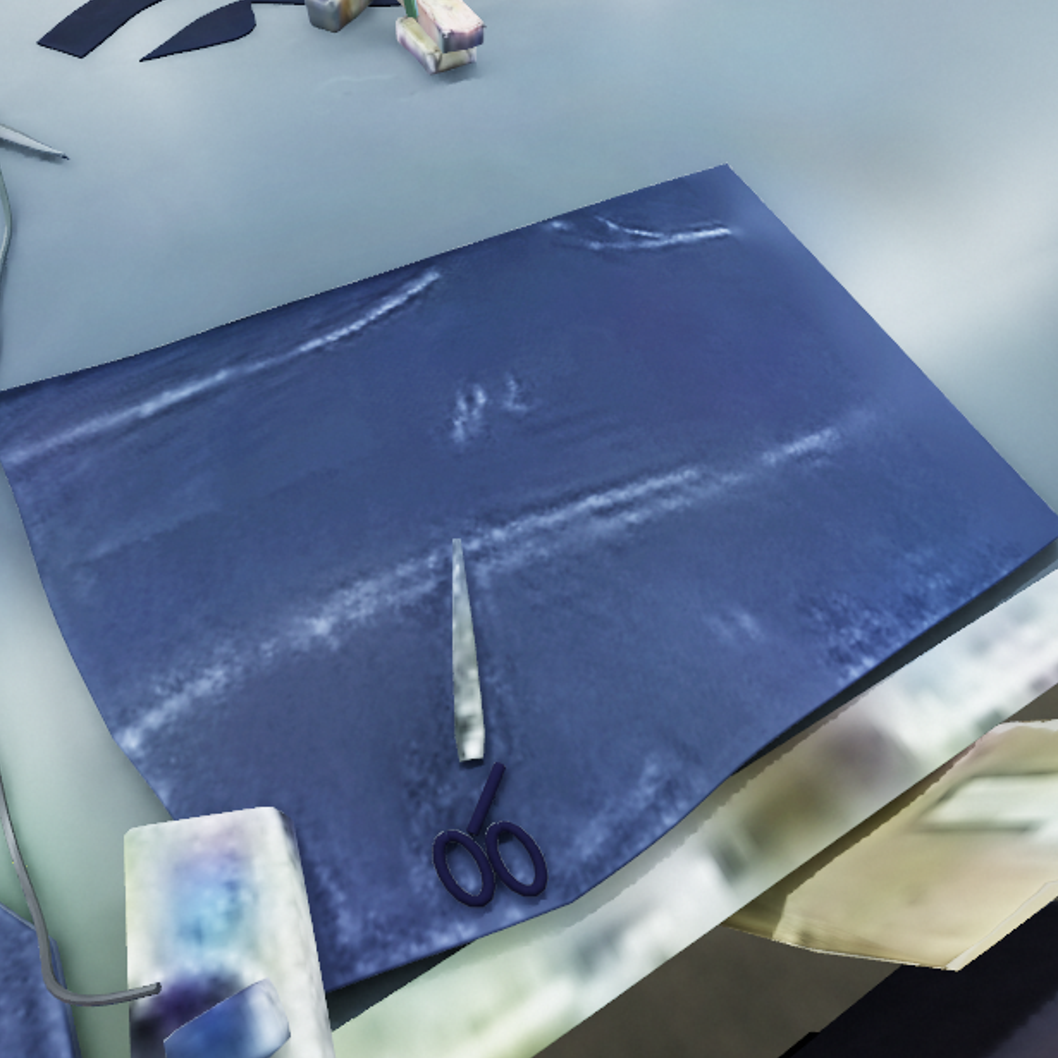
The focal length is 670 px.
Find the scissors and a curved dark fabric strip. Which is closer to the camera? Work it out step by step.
Scissors: at (461, 615), depth: about 55.3 cm
Curved dark fabric strip: at (131, 2), depth: about 91.3 cm
Compare the depths: 55.3 < 91.3
Closer: scissors
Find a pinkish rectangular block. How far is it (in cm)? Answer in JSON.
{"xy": [441, 7], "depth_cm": 85.9}
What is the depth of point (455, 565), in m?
0.573
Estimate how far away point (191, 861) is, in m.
0.434
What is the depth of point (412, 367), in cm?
66.6
